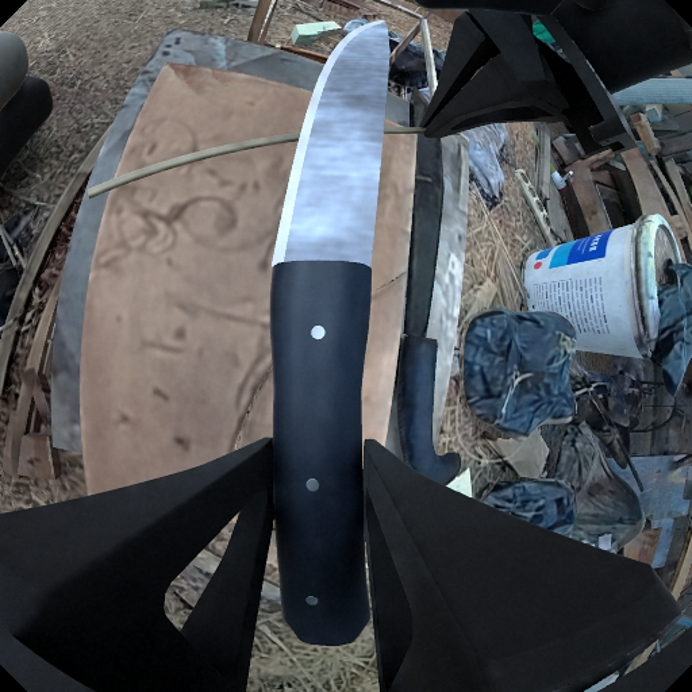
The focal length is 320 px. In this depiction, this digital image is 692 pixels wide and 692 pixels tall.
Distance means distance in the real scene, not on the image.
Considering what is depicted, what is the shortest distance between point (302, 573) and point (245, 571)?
21mm

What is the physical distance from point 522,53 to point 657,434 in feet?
4.74

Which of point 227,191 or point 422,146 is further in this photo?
point 422,146

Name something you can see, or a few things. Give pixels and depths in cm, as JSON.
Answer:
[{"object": "thin light stick", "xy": [119, 183], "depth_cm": 8.5}, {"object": "steel knife", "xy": [334, 575], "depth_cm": 7.1}, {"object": "wooden slat", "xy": [23, 421], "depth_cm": 22.3}, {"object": "dark plastic bag", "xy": [502, 366], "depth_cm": 46.9}]

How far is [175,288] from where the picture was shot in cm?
15.3

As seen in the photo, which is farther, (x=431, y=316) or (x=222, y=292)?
(x=431, y=316)

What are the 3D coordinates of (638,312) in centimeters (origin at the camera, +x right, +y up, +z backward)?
(49.8, 5.6, -39.1)

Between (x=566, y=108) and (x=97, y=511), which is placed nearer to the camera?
(x=97, y=511)

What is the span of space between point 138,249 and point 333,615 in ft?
0.59

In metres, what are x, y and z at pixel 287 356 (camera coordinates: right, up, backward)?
(-0.014, -0.002, -0.077)

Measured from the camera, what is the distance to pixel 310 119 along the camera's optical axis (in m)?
0.09

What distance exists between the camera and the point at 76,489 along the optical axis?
256mm

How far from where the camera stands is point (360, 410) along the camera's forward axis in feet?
0.26

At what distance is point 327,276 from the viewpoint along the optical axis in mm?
78

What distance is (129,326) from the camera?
0.14 metres

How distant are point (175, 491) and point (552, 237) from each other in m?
1.01

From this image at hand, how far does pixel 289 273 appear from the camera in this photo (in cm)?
7.9

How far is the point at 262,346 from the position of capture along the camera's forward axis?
0.575 ft
